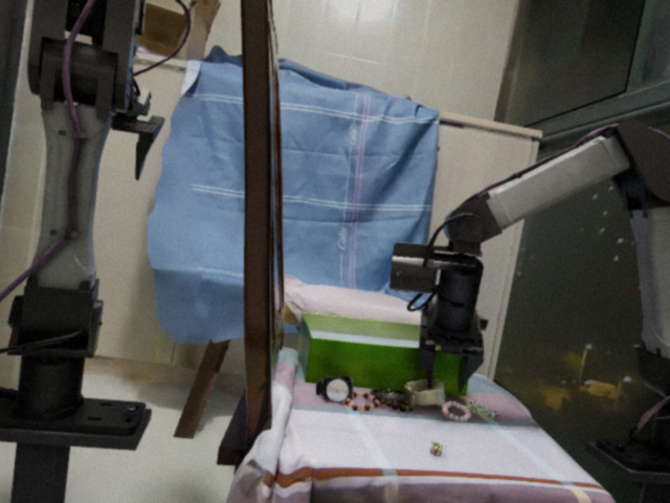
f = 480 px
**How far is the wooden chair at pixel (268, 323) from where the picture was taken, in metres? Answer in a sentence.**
It's roughly 0.50 m from the lens.

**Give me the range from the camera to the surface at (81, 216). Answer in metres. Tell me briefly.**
About 0.50 m.

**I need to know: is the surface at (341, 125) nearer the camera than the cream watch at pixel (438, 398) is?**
No

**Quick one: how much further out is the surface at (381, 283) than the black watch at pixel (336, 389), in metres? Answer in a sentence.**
It's 0.99 m farther away.

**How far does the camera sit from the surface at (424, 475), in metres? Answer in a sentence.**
The surface at (424, 475) sits about 0.53 m away.

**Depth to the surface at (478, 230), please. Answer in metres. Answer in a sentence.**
The surface at (478, 230) sits about 0.65 m away.

